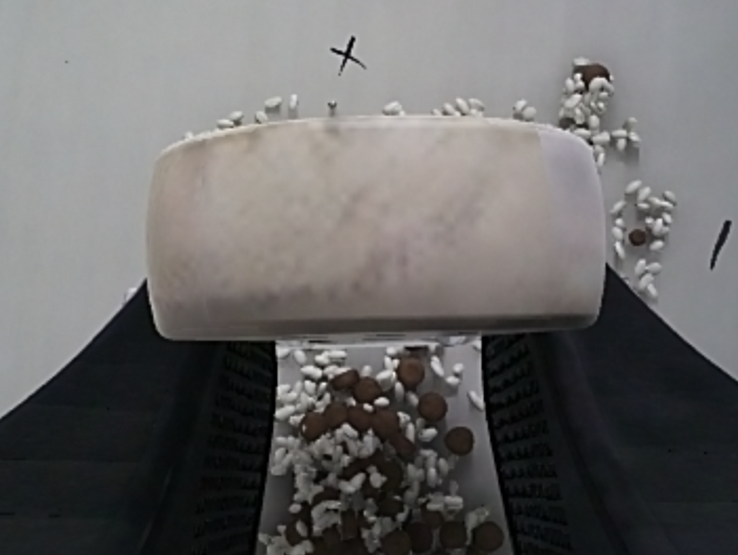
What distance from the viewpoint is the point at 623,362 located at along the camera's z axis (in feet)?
0.28

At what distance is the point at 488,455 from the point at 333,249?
260 mm

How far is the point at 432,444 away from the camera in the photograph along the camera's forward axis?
30.6 centimetres

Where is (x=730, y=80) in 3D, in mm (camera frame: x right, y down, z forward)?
(95, -52, 314)

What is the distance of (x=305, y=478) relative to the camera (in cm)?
29.7

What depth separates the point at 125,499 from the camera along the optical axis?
7.1 centimetres

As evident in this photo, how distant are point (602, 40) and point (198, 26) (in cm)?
10.7

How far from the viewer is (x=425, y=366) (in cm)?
30.8

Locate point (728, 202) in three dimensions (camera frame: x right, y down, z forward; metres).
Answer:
(0.093, -0.019, 0.311)

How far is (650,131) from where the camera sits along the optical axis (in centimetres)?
31.3

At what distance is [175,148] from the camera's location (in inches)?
2.27

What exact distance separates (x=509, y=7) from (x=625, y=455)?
0.26m

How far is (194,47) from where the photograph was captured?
0.32 meters

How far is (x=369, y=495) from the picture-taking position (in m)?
0.30

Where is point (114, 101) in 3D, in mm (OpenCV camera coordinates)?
(-67, -46, 314)

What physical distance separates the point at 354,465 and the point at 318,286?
25.1 cm
